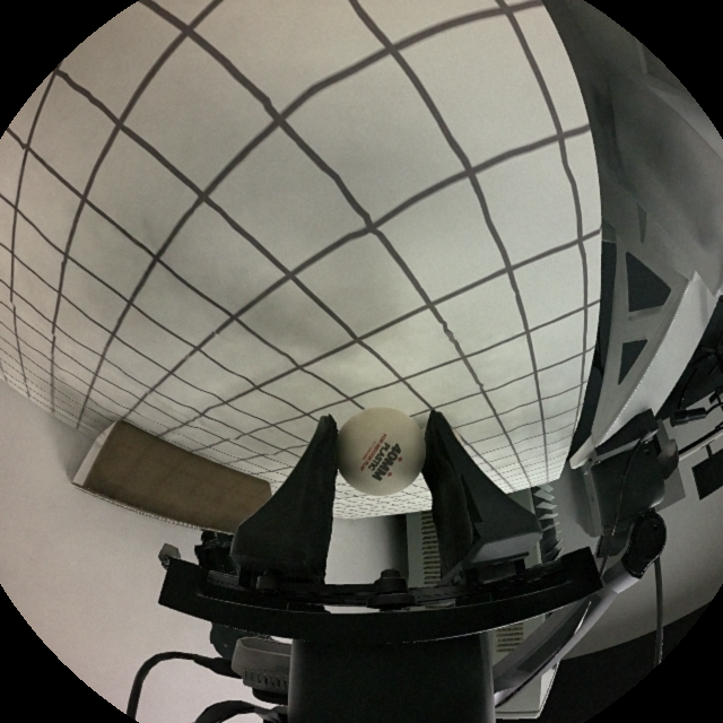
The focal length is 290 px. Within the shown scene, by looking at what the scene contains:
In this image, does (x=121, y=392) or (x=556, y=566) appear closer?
(x=556, y=566)

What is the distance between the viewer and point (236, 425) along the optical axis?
23.4cm

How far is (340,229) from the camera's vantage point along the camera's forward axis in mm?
98

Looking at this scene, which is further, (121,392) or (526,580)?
(121,392)

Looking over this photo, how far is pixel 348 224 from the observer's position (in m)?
0.096

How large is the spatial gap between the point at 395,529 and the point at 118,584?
3.194ft

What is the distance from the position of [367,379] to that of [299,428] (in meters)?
0.091

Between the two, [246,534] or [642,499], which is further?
[642,499]

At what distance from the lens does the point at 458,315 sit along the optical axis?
0.436 feet

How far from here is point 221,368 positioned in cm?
16.3

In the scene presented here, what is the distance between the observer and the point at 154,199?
0.079 metres

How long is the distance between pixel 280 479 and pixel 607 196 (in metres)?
0.601

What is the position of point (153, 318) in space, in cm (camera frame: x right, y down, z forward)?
(-11.1, -2.3, 12.7)

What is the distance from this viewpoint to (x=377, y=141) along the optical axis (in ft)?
0.236

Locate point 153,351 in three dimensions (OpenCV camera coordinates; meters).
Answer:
(-0.129, -0.006, 0.149)

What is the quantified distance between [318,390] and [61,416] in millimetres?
421

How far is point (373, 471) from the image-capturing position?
0.105 metres
